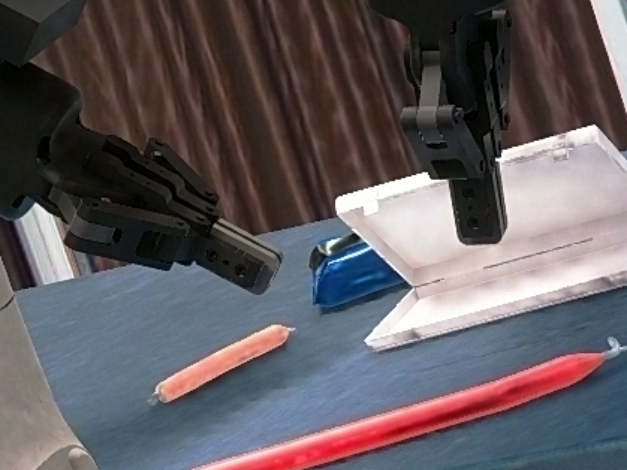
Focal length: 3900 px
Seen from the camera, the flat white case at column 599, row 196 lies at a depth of 6.4 ft.
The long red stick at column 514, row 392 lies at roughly 5.6 ft from the camera.
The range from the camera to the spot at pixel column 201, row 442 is 6.1 ft.
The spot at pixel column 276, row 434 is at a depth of 5.9 ft.
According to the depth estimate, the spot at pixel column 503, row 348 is 6.0 ft from the camera.
